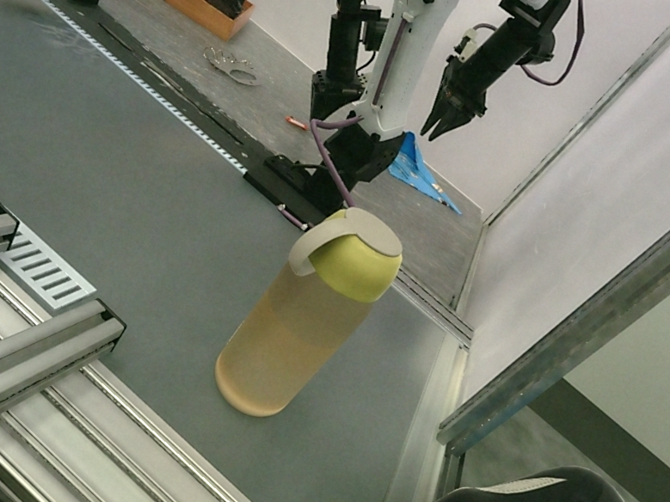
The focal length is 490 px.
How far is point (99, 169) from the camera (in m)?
0.513
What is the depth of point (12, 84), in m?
0.534
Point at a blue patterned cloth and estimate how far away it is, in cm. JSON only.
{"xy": [402, 169], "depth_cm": 118.0}
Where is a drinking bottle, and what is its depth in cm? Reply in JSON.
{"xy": [308, 326], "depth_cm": 33.4}
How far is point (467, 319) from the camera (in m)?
0.877
